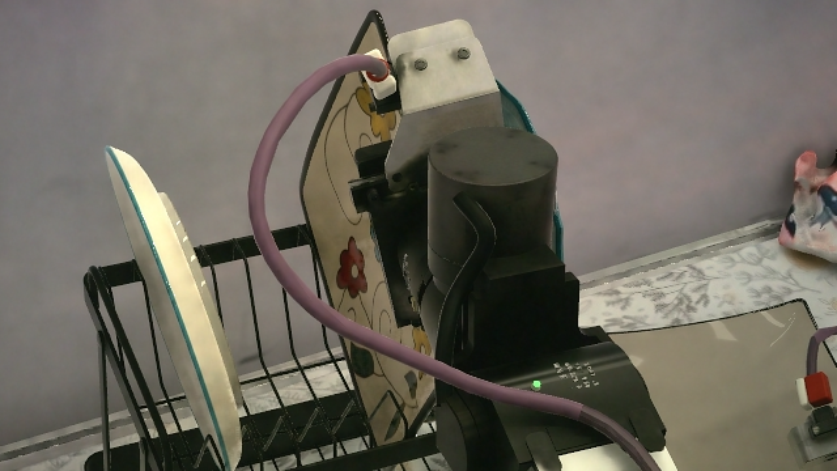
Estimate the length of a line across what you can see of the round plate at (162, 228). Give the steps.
Physical span: about 18.3 cm
Opposite edges: (128, 154), (239, 459)
Span in the image = sqrt((239 - 128)^2 + (459 - 154)^2) = 325 px
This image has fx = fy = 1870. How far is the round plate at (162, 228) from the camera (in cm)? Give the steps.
Distance = focal length * physical span / span in the image = 1870 * 18.3 / 325 = 105.3 cm
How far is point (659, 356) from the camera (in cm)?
148.0
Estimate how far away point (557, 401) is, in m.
0.77
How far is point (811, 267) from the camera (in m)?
1.61
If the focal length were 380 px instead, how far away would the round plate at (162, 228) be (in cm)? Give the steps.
Distance = focal length * physical span / span in the image = 380 * 18.3 / 325 = 21.4 cm
